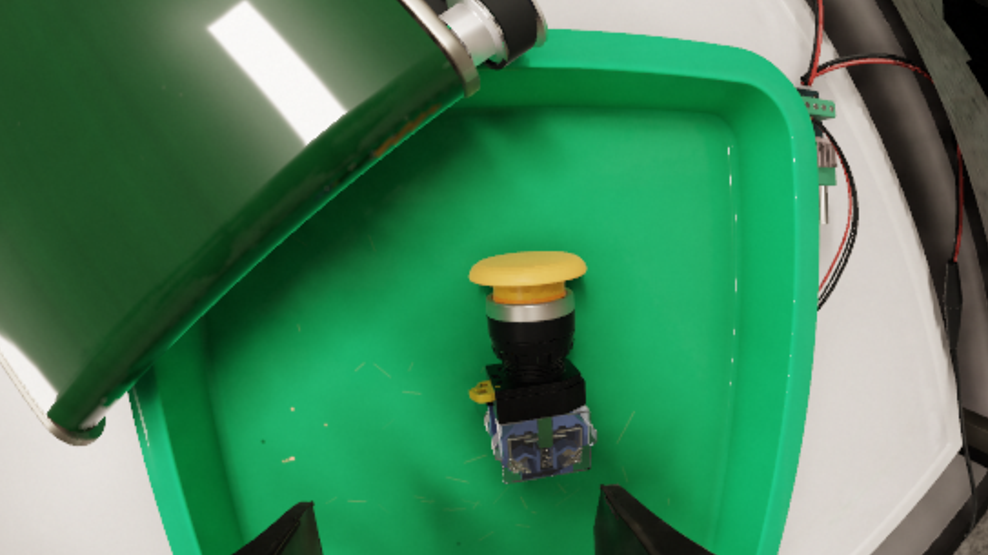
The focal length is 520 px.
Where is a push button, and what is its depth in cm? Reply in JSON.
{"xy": [544, 397], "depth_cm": 16.3}
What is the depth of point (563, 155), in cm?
17.7
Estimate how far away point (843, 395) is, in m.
0.209
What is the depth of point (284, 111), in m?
0.106
